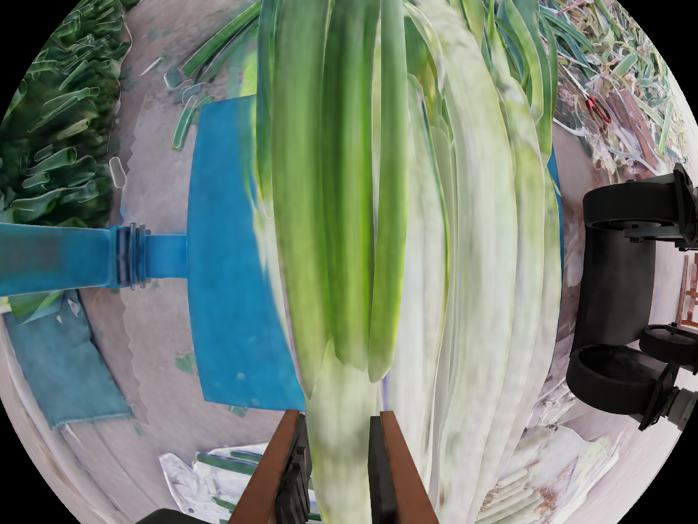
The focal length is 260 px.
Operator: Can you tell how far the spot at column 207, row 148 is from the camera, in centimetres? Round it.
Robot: Approximately 21 cm
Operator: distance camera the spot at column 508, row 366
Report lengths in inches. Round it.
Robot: Approximately 5 in
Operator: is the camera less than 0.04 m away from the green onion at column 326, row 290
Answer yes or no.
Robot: No
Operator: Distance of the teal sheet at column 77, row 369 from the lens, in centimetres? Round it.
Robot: Approximately 31 cm
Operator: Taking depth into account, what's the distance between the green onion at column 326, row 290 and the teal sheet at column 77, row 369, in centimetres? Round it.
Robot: Approximately 70 cm
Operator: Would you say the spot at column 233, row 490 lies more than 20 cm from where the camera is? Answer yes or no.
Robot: Yes
